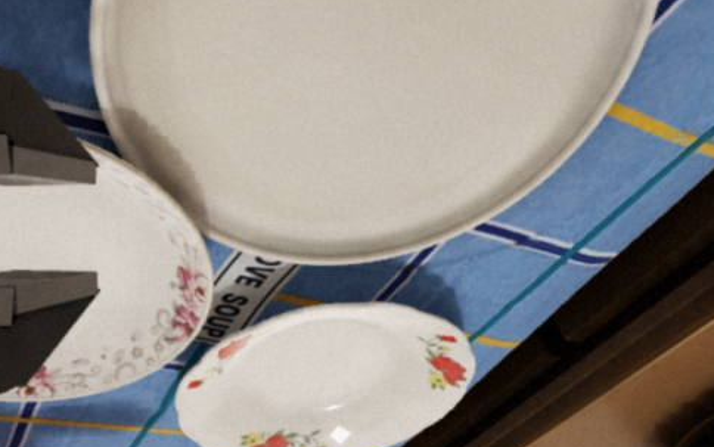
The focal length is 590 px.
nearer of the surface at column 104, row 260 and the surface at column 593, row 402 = the surface at column 104, row 260
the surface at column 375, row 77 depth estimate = 24 cm
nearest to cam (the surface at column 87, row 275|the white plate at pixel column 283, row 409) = the surface at column 87, row 275
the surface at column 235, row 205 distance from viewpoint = 27 cm
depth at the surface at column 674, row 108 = 29 cm
